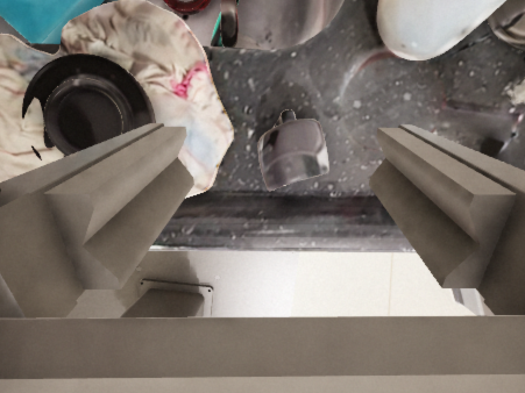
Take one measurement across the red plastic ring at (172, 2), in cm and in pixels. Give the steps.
Real size ≈ 4.7 cm
Edges: (164, 1), (210, 1)
Apparent size = 210 - 164 = 46 px
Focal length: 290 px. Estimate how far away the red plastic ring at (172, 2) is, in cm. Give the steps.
Distance = focal length * real size / apparent size = 290 * 4.7 / 46 = 29.6 cm
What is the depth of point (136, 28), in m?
0.171
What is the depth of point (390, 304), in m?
1.173
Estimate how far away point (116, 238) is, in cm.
6.1
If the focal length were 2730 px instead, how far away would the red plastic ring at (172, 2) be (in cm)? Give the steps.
Distance = focal length * real size / apparent size = 2730 * 4.7 / 46 = 278.9 cm
